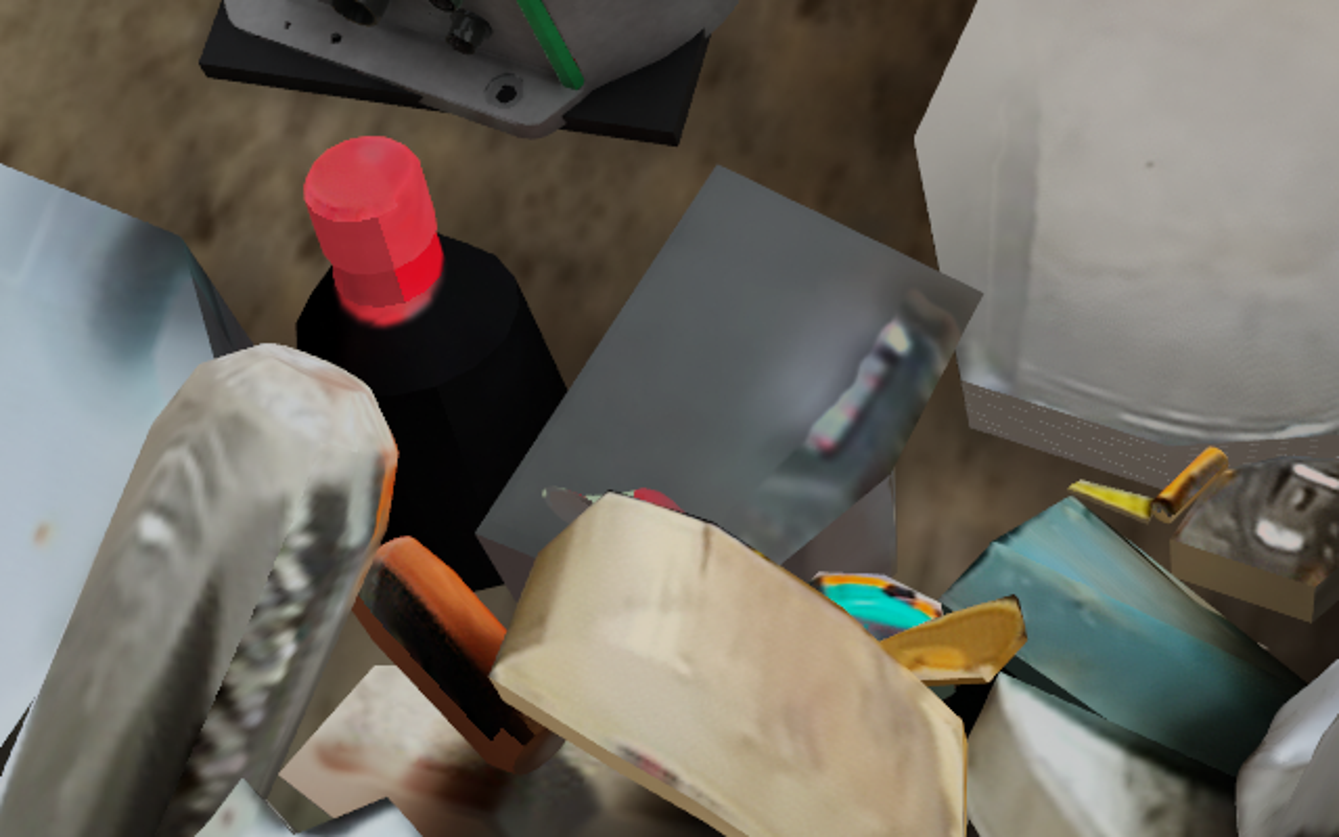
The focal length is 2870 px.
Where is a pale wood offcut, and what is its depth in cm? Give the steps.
Position in the image: (773, 716)
Opposite edges: (682, 807), (816, 590)
Span in pixels = √((816 - 682)² + (807 - 590)²) = 255 px
True span ≈ 7.4 cm
Depth = focal length · true span / span in pixels = 2870 · 7.4 / 255 = 83.3 cm
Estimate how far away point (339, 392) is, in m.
0.85
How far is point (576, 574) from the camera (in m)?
0.84
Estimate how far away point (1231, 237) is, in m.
1.02
